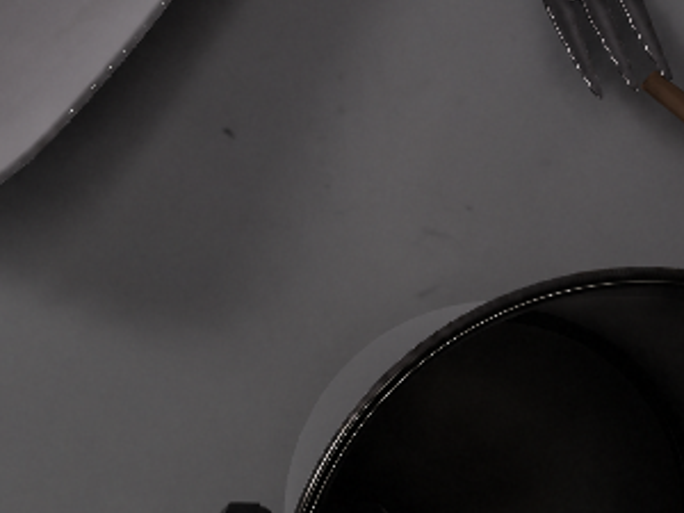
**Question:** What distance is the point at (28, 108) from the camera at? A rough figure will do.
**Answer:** The camera is 21cm from the point at (28, 108).

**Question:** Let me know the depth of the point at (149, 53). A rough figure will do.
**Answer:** I'd estimate 23cm.

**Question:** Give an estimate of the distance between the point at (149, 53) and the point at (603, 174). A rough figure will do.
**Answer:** Roughly 12cm in a straight line.

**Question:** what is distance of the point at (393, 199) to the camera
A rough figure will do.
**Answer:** Depth: 23cm.

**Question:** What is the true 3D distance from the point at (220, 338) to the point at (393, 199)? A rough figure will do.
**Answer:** 5cm or so.

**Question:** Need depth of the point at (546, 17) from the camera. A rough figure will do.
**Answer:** It's about 24cm away.

